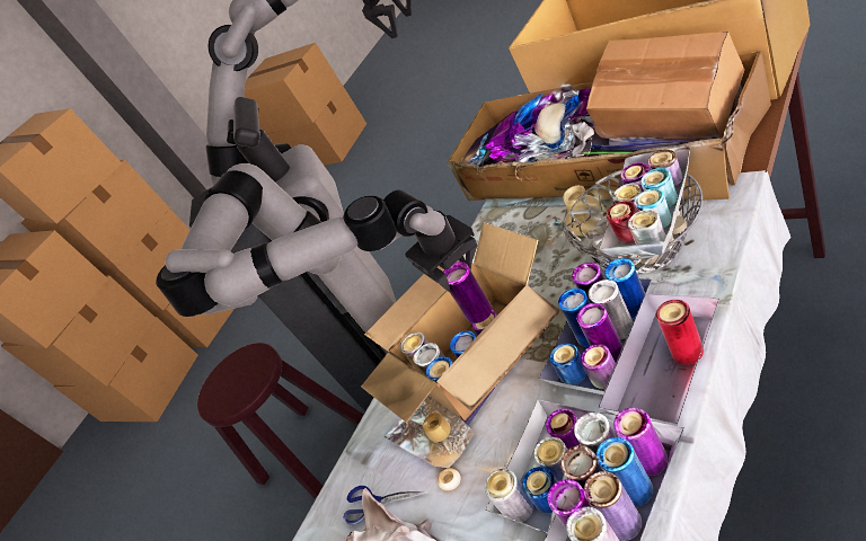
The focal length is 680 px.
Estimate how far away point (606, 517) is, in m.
0.921
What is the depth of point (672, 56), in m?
1.347
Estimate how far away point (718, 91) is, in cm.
130.9
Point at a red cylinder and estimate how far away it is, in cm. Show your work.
Pixel: (681, 339)
Edges: (668, 300), (693, 363)
Span in pixels = √((693 - 668)² + (363 - 300)²) = 68 px
Actual span ≈ 11.6 cm
Distance = focal length · actual span / span in pixels = 680 · 11.6 / 68 = 116.0 cm
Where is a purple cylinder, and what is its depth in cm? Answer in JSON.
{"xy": [465, 292], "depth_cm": 114.4}
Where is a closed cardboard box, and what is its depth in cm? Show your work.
Pixel: (626, 104)
Edges: (592, 85), (739, 85)
Span in pixels = 739 - 592 = 147 px
Actual span ≈ 29.1 cm
Distance = focal length · actual span / span in pixels = 680 · 29.1 / 147 = 134.6 cm
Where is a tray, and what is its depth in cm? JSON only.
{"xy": [669, 442], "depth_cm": 102.9}
